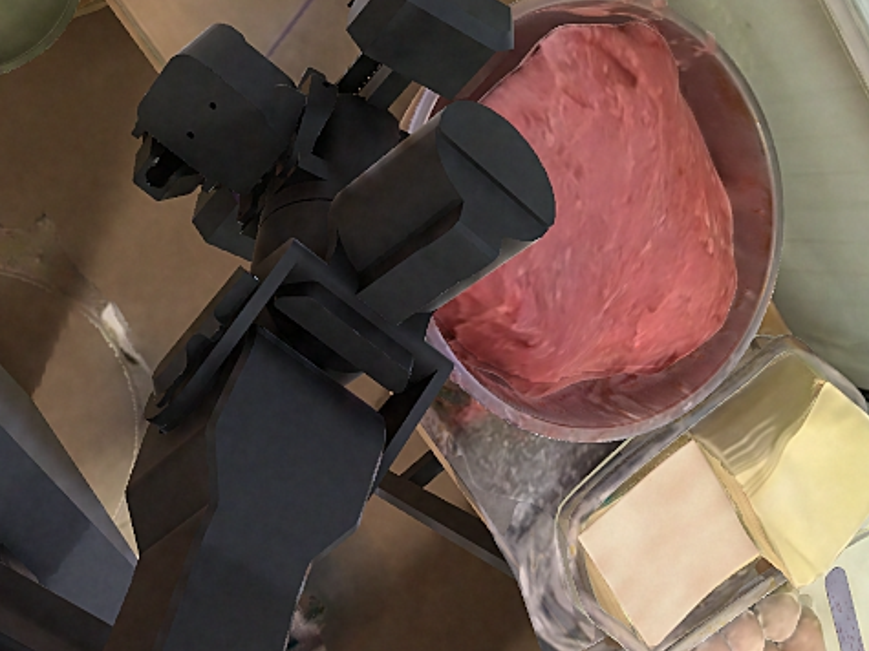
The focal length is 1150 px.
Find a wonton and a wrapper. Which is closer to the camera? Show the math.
Wonton: at (804, 644), depth ≈ 76.3 cm
Wrapper: at (650, 547), depth ≈ 68.9 cm
Comparison: 68.9 < 76.3
Closer to the camera: wrapper
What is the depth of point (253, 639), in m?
0.319
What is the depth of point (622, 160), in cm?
61.3
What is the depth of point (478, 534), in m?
1.054
